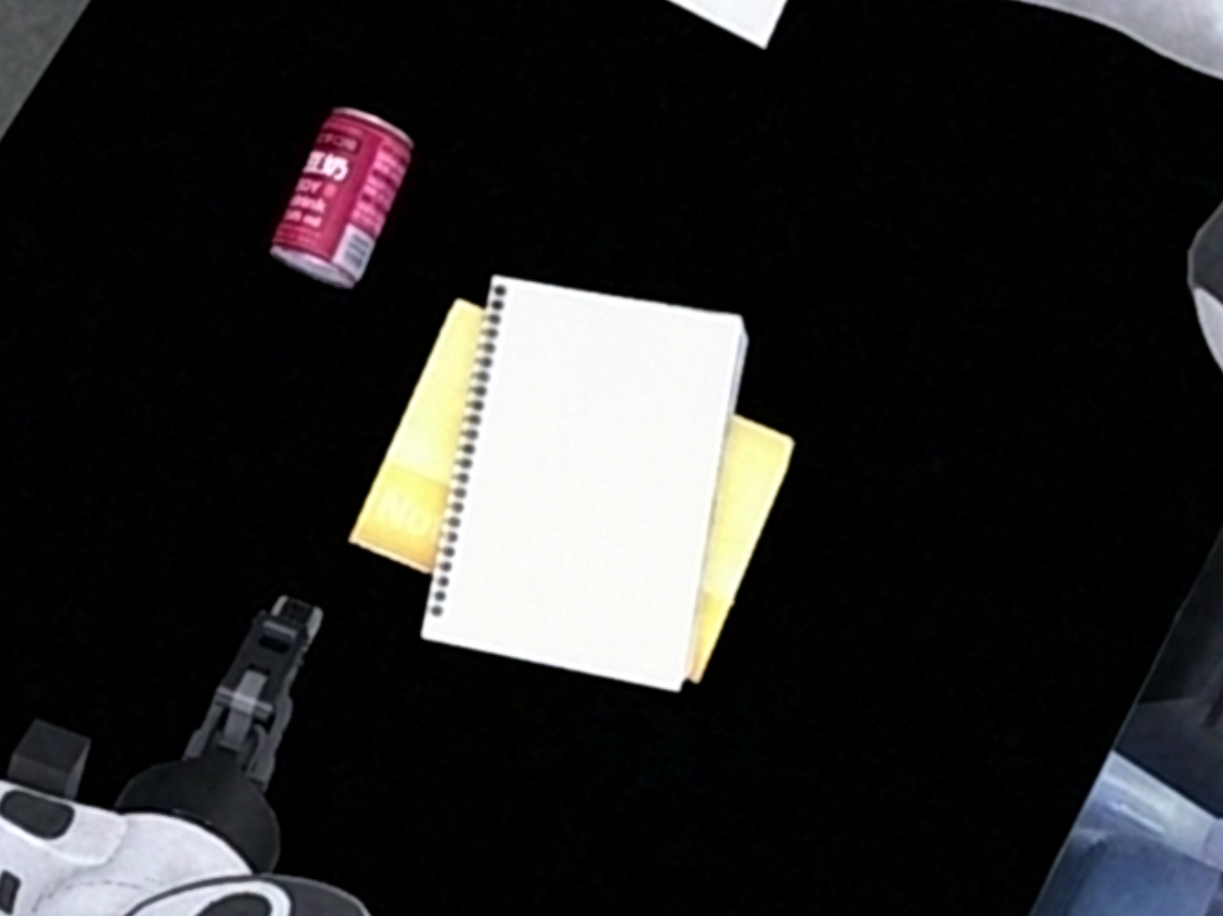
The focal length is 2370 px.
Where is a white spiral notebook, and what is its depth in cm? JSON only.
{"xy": [602, 489], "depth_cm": 132.4}
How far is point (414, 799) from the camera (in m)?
1.303
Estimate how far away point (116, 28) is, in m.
1.336
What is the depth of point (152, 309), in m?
1.318
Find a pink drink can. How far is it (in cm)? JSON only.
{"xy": [351, 143], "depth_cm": 129.4}
